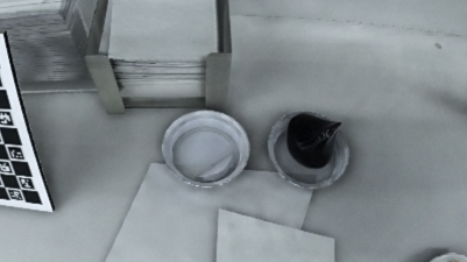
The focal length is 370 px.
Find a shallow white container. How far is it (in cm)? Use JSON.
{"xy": [227, 142], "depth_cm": 41.7}
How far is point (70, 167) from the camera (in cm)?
41.3
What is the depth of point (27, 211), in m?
0.389
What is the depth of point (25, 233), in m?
0.378
